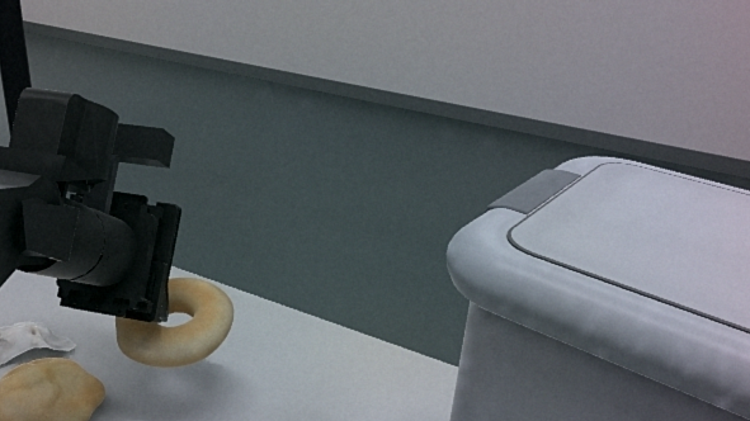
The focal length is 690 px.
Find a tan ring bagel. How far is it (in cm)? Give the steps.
Position in the image: (132, 337)
Endpoints: (131, 358), (224, 292)
Apparent span = √((224 − 131)² + (358 − 292)²) = 114 px
True span ≈ 10.5 cm
Depth = focal length × true span ÷ apparent span = 690 × 10.5 ÷ 114 = 63.6 cm
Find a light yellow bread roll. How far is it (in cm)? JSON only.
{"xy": [33, 396], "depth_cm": 64.2}
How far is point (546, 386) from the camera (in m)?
0.304
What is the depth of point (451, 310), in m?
2.318
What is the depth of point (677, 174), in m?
0.399
